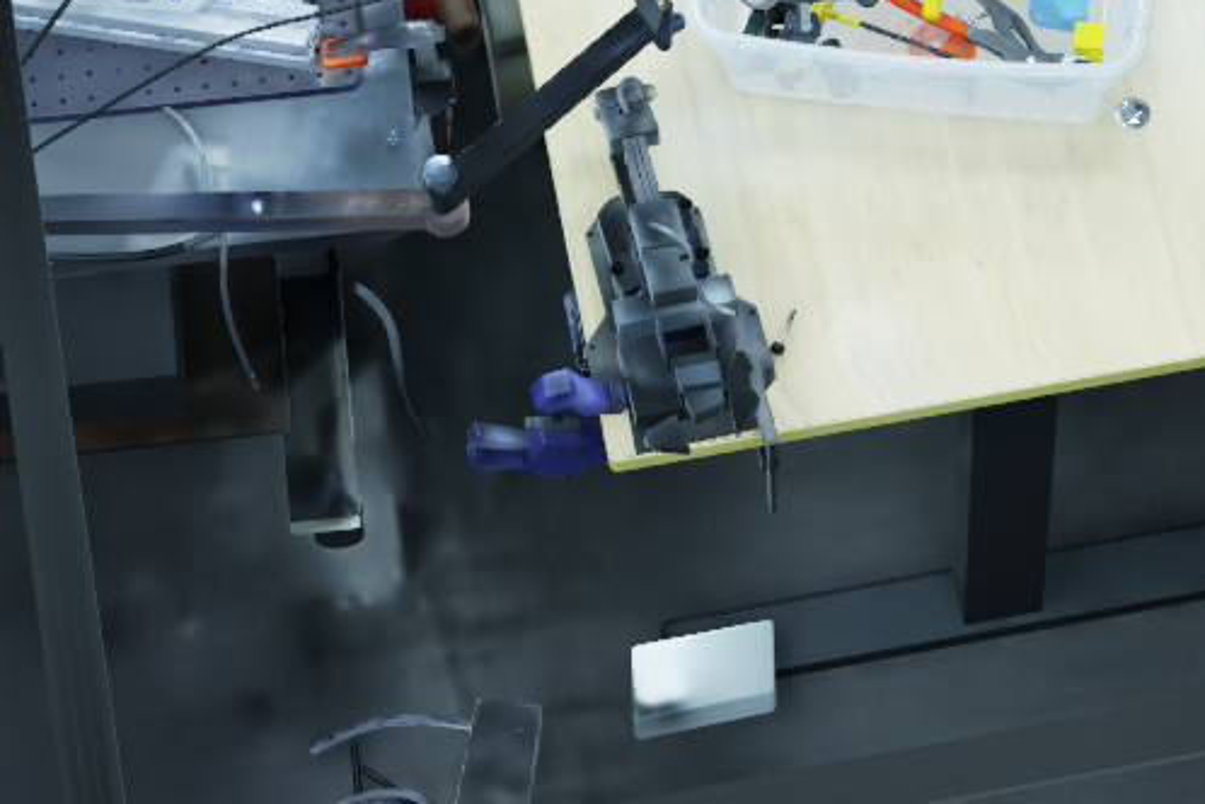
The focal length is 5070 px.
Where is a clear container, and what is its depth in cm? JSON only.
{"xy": [879, 18], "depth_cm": 447.7}
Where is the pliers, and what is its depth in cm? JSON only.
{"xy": [1002, 15], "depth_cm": 446.4}
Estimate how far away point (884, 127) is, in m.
4.436
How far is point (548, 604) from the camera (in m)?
5.056
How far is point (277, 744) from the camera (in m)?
4.992
